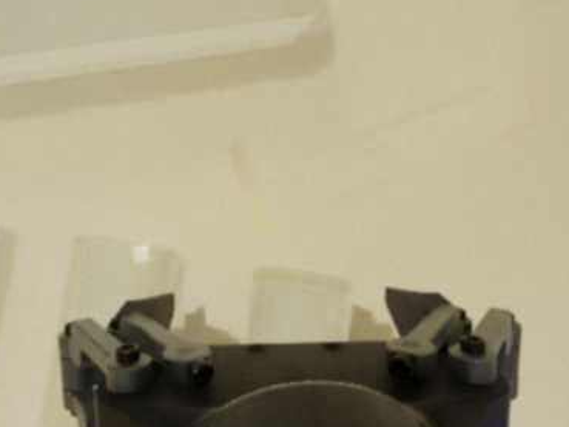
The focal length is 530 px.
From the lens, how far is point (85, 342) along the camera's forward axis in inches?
5.23

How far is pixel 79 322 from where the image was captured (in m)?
0.14

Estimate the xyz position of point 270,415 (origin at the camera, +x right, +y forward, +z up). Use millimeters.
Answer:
(-2, 82, -32)

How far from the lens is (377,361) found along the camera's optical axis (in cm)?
13.0

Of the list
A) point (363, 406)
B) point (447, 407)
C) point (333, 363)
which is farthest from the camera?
point (333, 363)

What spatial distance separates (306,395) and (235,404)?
0.54 inches

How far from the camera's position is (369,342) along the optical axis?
5.61 inches

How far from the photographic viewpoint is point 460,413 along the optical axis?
0.354ft

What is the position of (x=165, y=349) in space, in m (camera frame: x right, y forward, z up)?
(-0.028, 0.122, -0.032)

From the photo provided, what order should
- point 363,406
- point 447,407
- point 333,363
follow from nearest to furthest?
1. point 363,406
2. point 447,407
3. point 333,363

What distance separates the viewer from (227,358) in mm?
132

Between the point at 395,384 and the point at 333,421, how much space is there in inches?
1.73

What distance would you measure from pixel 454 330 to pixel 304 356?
1.78 inches

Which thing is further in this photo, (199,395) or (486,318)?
(486,318)

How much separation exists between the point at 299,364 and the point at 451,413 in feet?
0.12

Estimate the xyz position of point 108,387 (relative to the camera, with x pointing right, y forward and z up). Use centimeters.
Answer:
(-3.9, 11.3, -3.9)

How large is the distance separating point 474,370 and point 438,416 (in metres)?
0.02

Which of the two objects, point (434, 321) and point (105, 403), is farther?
point (434, 321)

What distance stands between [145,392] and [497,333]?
85 millimetres

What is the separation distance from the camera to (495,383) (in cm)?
11.9

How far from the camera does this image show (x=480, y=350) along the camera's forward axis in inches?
4.65

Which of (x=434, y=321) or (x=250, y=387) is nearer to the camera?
(x=250, y=387)

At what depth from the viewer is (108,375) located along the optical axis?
0.11 m
